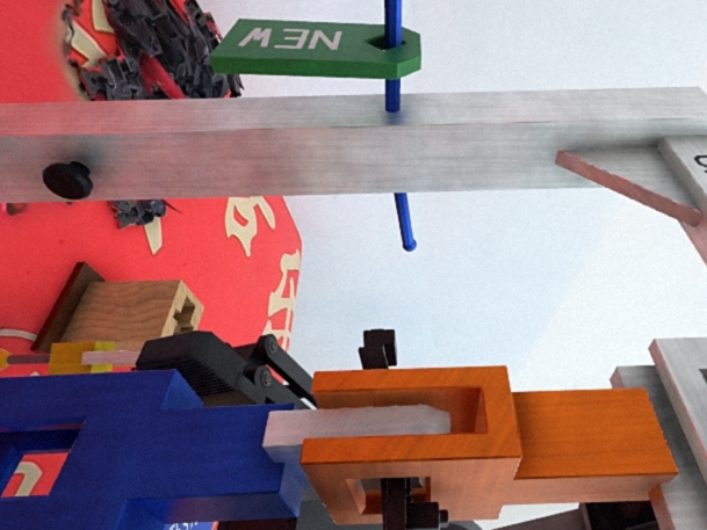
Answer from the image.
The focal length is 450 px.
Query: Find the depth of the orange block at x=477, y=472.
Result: Somewhere near 7.3 centimeters.
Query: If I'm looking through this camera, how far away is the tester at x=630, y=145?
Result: Its depth is about 13.6 centimeters.
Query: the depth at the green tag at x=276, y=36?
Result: Depth: 13.7 centimeters.
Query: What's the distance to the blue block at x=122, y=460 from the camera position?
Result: Somewhere near 8.9 centimeters.
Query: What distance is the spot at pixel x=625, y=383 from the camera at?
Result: The depth is 8.6 centimeters.
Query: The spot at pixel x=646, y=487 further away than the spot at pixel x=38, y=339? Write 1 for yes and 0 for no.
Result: 0
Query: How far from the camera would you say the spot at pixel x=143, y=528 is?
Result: 8.9 centimeters or so.
